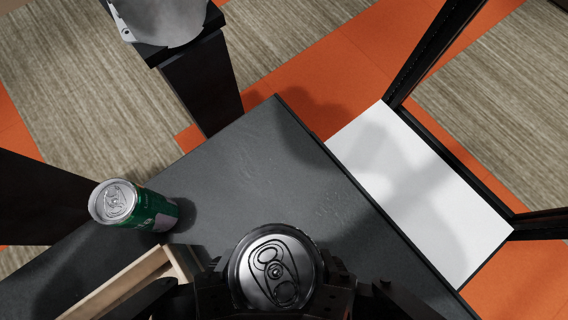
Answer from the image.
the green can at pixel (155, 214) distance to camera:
0.334 meters
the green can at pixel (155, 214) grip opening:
0.055 meters
